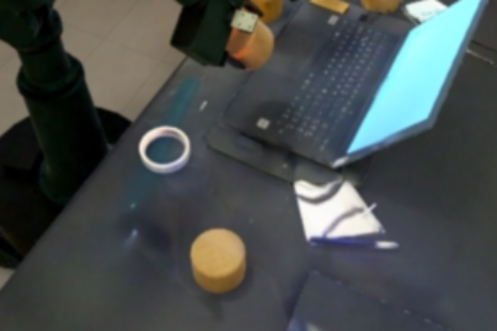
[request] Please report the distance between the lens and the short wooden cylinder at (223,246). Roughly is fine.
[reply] about 41in
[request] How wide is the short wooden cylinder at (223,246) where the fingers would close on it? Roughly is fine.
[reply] about 3in
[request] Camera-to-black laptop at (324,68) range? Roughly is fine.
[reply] about 51in
